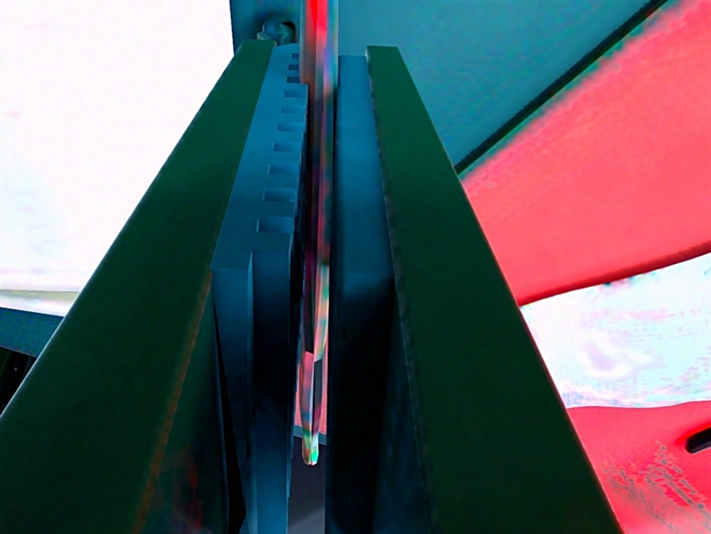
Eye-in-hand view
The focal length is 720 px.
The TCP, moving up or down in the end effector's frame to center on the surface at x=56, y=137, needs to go 0.045 metres down.
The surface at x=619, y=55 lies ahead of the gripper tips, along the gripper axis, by 0.117 metres.
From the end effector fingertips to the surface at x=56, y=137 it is 0.152 metres.
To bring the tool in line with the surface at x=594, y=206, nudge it right.
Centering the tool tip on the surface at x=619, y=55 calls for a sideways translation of 0.078 metres to the right.
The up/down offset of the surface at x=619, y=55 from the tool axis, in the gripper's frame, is 0.021 metres down.
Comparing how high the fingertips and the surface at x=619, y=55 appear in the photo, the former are lower.
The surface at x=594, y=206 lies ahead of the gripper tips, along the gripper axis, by 0.136 metres.
